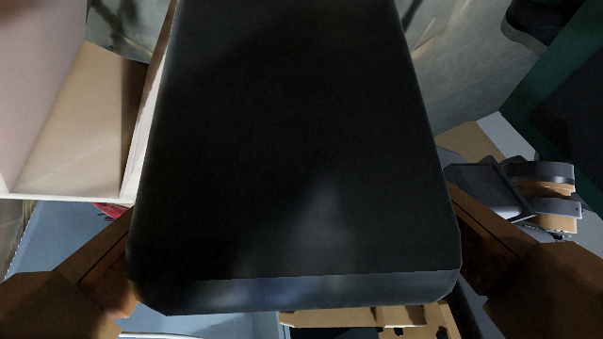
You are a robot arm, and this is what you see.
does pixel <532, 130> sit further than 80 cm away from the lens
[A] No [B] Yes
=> A
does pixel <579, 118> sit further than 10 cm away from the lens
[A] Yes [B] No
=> A
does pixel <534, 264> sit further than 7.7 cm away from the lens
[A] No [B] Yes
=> A
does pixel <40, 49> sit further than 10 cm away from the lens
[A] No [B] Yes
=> B
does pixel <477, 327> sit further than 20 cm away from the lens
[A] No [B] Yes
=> A
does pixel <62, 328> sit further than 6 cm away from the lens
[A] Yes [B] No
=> B
